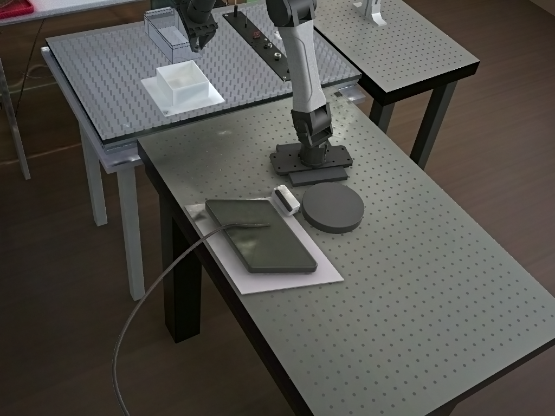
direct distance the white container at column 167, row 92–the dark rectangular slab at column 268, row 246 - 0.59 m
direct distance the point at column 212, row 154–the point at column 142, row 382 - 0.82 m
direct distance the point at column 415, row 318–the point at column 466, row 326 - 0.10 m
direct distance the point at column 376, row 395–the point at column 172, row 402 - 0.95 m
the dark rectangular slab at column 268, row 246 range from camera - 1.26 m
